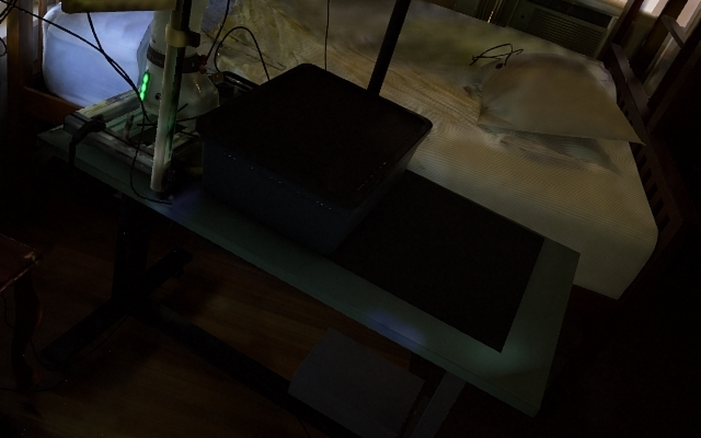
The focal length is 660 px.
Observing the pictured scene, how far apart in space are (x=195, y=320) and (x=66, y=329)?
405mm

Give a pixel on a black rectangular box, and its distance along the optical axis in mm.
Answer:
(337, 129), 1509 mm

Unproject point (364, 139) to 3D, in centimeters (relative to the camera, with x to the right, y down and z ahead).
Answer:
(3.1, -18.2, 150.8)

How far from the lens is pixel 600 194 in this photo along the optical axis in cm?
207.0

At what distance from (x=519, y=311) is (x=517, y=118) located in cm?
94.8

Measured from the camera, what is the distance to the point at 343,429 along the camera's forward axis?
76.09 inches

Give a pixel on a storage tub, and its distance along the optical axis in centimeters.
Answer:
(255, 189), 139.2 centimeters

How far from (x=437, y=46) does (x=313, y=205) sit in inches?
65.35

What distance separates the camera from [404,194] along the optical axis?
1701 mm

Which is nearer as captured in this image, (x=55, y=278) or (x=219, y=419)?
(x=219, y=419)

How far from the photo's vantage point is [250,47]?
6.999 ft

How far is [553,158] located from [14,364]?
5.719 ft

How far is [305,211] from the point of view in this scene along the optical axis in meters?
1.36

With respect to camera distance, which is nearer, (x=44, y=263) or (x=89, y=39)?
(x=89, y=39)

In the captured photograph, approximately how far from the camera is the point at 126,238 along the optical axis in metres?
1.90

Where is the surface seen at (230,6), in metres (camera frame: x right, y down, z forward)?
(-0.417, -0.741, 2.289)

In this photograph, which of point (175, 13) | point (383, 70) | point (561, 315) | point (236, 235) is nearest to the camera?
point (175, 13)

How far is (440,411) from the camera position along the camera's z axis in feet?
5.54

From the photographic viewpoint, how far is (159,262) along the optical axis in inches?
89.38

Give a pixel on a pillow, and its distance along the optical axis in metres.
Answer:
(505, 102), 2.236 metres
